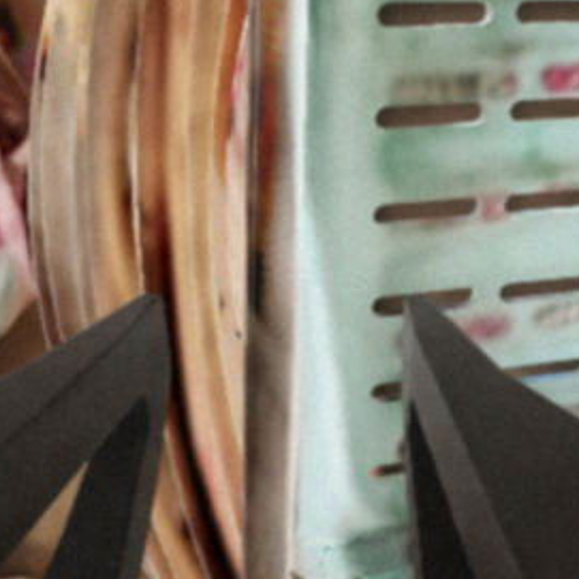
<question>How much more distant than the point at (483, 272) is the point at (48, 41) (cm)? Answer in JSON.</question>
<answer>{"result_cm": 5.9}</answer>
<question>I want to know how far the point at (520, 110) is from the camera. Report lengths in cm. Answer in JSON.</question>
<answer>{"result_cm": 15.6}</answer>
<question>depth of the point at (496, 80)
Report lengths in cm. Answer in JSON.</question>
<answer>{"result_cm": 14.9}</answer>
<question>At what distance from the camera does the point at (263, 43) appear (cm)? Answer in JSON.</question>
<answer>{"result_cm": 11.6}</answer>
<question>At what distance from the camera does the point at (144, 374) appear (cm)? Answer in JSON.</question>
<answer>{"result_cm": 11.5}</answer>
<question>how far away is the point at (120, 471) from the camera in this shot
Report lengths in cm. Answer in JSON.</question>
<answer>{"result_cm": 11.5}</answer>
